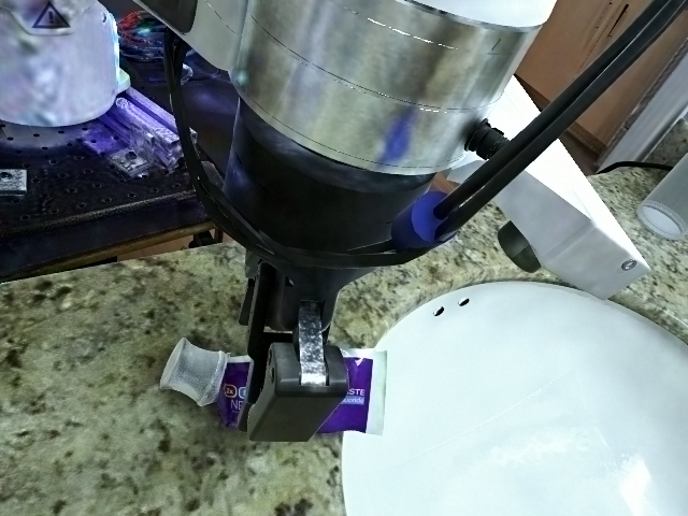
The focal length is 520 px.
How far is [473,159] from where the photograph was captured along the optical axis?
17.9 centimetres

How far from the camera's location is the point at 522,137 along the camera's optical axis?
0.118 meters

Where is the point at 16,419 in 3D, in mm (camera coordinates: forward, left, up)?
(280, 175, -87)

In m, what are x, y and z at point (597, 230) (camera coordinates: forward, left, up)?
(0.159, -0.077, 0.008)

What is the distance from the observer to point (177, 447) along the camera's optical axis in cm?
29.4

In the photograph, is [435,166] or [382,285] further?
[382,285]

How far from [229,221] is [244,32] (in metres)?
0.057

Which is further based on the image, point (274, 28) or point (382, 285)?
point (382, 285)

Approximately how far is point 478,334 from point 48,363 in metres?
0.382

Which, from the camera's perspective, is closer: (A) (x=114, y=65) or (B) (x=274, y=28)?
(B) (x=274, y=28)

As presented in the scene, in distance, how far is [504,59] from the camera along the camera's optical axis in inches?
5.39

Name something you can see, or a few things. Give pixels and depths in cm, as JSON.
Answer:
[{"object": "black power cord", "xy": [667, 167], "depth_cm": 66.8}]

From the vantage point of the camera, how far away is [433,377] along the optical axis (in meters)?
0.502

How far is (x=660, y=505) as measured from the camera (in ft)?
1.686

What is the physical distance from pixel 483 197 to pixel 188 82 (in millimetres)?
754

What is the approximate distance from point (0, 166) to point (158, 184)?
155 mm

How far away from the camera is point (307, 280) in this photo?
19.1 cm

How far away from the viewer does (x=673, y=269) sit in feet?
1.905
